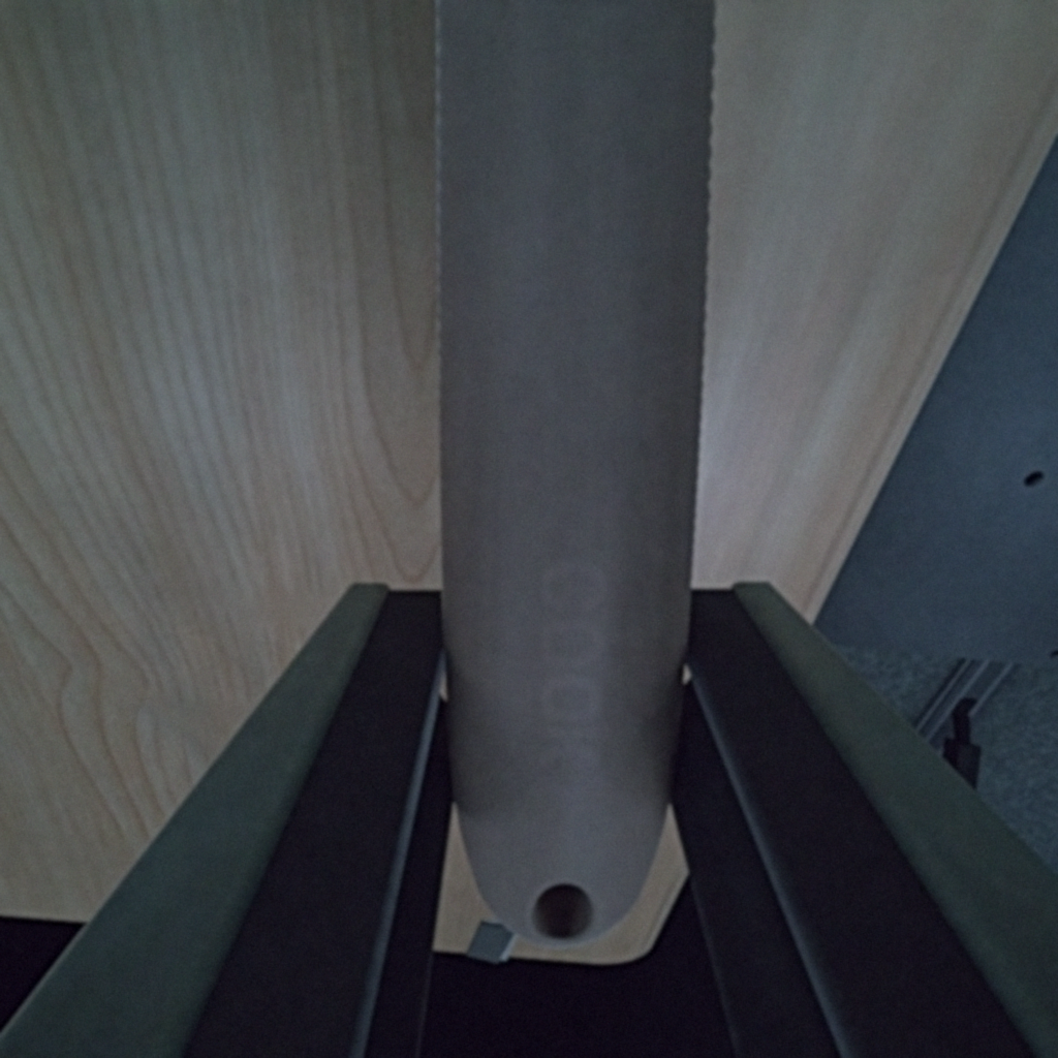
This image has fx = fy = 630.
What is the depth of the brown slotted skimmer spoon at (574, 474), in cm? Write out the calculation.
True size ≈ 2.1 cm
Endpoints: (439, 474), (698, 474)
Apparent size = 698 − 439 = 259 px
Distance from the camera = focal length × true size ÷ apparent size = 630 × 2.1 ÷ 259 = 5.1 cm
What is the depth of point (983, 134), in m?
0.124
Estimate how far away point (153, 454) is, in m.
0.170
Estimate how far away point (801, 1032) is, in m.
0.042
